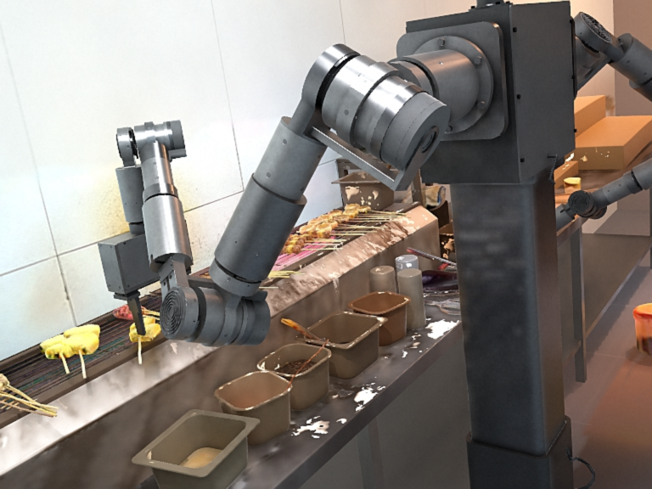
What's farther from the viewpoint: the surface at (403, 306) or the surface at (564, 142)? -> surface at (403, 306)
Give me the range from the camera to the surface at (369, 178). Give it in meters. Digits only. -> 2.16
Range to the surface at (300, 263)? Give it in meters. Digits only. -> 1.64
